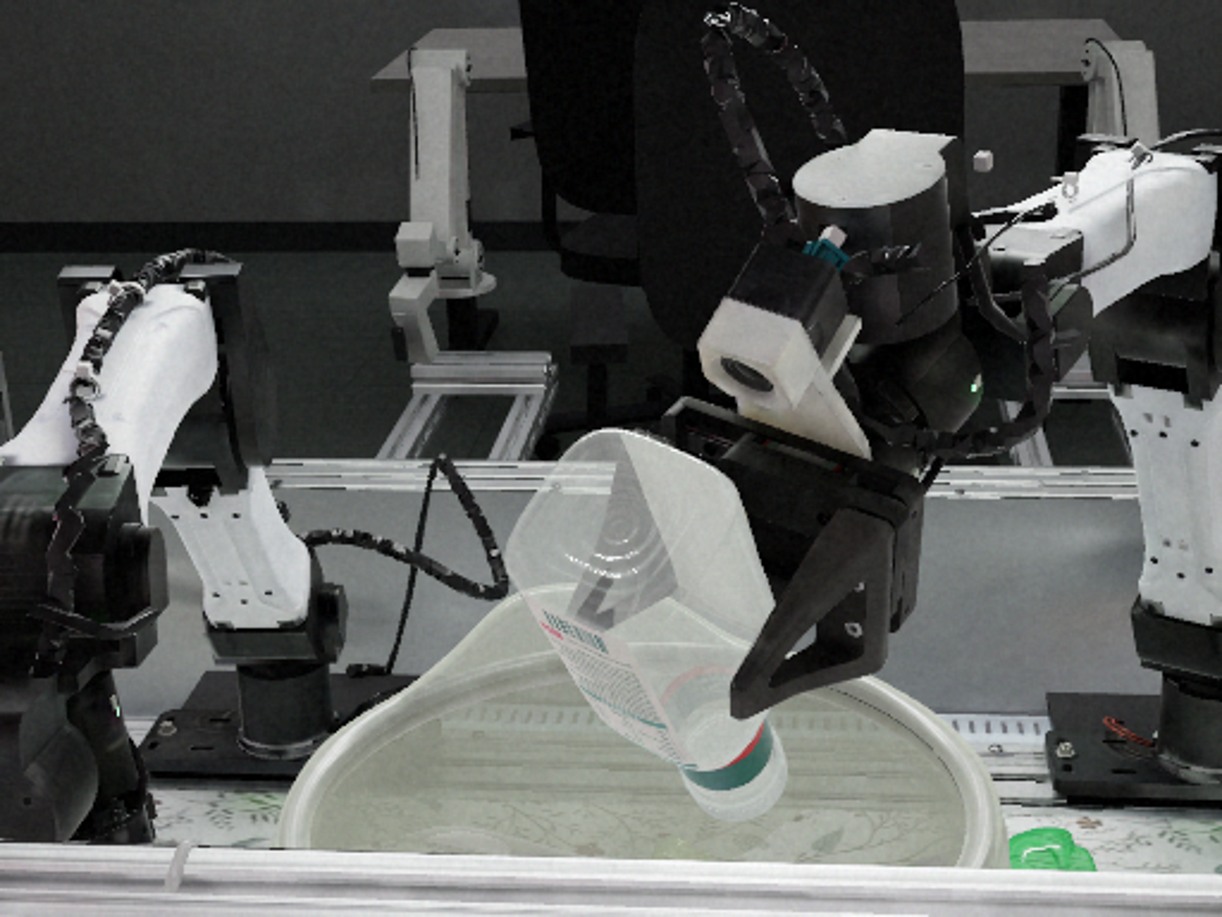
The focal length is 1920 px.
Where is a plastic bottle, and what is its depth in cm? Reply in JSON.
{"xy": [669, 607], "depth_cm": 57.8}
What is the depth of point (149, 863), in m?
0.430
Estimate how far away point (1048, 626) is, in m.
1.466
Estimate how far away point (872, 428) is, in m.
0.713
